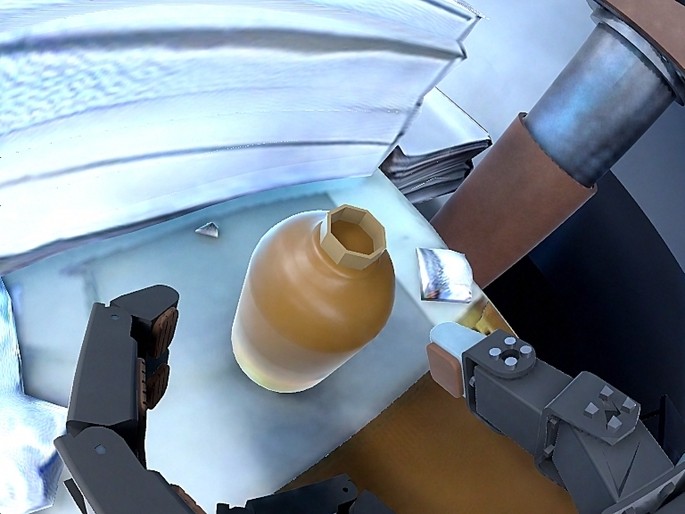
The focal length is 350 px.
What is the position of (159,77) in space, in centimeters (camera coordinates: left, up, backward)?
(8.8, 8.6, -13.7)

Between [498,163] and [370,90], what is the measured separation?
0.283 metres

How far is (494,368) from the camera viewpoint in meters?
0.095

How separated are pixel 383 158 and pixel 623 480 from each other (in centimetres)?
29.2

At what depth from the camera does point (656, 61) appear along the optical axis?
22.0cm

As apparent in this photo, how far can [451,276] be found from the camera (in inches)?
11.59

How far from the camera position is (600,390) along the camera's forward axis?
0.071 metres

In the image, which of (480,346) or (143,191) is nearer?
(480,346)

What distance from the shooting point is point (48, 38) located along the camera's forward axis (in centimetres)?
8.0

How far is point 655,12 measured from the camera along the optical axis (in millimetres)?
187

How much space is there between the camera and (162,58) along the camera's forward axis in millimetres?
127

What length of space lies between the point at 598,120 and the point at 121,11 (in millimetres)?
443

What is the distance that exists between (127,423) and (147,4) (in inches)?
5.62

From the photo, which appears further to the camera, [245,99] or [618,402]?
[245,99]

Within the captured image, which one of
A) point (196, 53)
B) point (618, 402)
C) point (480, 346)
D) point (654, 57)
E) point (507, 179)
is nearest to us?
point (618, 402)

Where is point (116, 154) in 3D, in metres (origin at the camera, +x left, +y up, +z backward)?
(0.117, 0.053, -0.150)

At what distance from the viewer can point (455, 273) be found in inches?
11.63

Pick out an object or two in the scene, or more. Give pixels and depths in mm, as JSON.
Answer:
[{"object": "small crumpled paper", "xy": [439, 282], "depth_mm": 292}, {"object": "amber bottle", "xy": [342, 294], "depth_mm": 129}]
